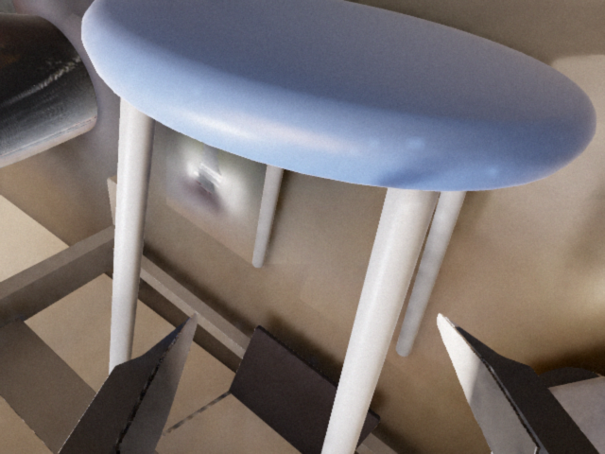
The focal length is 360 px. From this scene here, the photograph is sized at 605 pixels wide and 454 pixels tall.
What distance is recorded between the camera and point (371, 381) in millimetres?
226

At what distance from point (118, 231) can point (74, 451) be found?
10.27 inches

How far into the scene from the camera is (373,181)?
0.456 feet

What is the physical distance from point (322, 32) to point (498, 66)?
114mm

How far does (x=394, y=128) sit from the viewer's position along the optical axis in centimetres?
12.9

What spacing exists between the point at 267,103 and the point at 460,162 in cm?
7.6

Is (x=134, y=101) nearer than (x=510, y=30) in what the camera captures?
Yes

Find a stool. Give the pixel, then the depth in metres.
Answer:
[429, 129], 0.131 metres

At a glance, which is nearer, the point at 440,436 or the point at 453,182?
the point at 453,182

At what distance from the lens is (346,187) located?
0.510 metres

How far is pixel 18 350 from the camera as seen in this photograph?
0.694 m

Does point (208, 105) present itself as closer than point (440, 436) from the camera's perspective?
Yes

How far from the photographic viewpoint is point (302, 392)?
68.8cm

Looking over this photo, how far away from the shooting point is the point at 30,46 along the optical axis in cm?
63.1

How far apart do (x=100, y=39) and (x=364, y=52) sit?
5.17 inches

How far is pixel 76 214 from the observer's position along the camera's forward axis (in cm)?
108.2

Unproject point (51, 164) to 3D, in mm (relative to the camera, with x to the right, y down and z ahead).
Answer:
(-709, -178, 1007)

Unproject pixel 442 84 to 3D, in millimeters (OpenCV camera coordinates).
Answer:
(67, -68, 171)
